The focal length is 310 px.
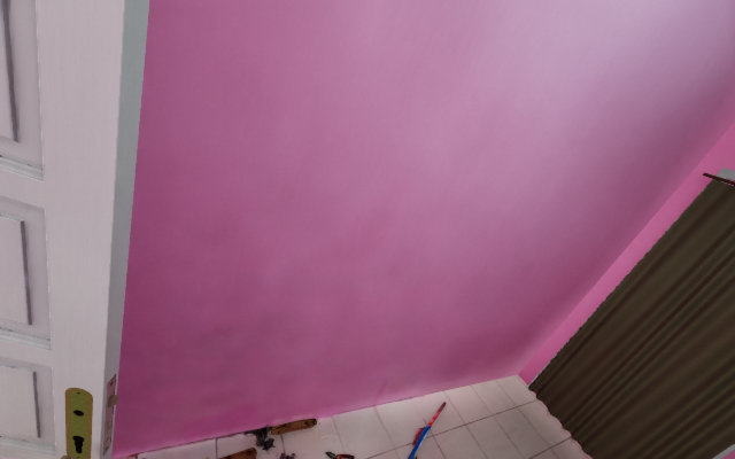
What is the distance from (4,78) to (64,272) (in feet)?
0.832

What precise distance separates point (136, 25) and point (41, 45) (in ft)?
0.317

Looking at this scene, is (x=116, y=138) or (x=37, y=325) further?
(x=37, y=325)

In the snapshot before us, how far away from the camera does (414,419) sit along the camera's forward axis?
1.940 m

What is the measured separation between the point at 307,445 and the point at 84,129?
172.3 cm

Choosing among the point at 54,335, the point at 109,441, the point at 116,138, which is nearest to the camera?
the point at 116,138

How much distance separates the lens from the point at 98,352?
0.510 metres

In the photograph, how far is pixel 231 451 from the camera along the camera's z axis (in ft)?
4.673

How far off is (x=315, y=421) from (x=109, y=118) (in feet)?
5.835

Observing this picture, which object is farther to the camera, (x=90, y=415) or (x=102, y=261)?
(x=90, y=415)

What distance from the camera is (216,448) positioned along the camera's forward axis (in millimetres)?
1414

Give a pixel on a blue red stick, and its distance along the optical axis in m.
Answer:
(419, 434), 1.848 m

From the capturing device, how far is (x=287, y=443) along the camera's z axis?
1544mm

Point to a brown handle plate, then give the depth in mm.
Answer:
(291,427), 1595 mm

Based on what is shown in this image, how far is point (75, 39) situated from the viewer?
321mm

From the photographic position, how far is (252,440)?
149.7 centimetres

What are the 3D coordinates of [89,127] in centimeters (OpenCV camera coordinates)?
(-32.6, -11.9, 35.9)

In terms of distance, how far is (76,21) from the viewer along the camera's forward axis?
1.032 feet

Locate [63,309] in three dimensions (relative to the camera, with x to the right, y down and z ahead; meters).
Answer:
(-0.466, 0.122, 0.470)
